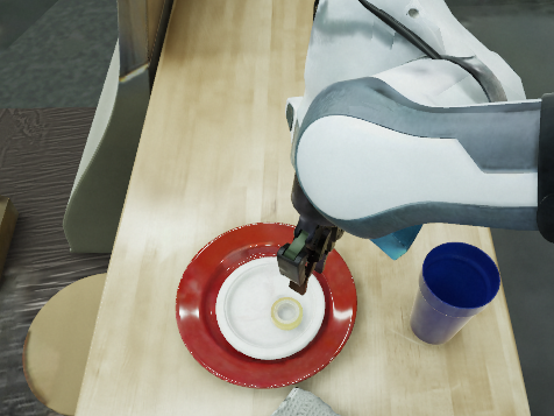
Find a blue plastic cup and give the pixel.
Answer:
[454, 283]

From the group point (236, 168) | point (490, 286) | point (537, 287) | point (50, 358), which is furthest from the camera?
point (537, 287)

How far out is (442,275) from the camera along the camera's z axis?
0.66m

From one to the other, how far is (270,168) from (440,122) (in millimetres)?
629

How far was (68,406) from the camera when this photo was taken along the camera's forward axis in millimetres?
972

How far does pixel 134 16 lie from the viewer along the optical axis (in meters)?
0.98

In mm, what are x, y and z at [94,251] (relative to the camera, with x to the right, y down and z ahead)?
(-684, 164, 1874)

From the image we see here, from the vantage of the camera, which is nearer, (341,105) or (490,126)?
(490,126)

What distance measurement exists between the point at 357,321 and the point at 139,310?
321mm

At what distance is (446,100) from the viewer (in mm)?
314

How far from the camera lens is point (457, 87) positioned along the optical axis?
324 mm

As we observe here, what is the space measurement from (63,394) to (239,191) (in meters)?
0.56

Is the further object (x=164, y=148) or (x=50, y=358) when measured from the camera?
(x=50, y=358)

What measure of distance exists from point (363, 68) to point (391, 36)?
2.9 centimetres

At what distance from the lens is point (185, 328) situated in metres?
0.69

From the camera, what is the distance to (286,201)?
84.0 centimetres

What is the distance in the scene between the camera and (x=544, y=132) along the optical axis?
0.23 meters

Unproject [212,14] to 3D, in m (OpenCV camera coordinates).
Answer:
(-0.143, -0.423, 1.143)
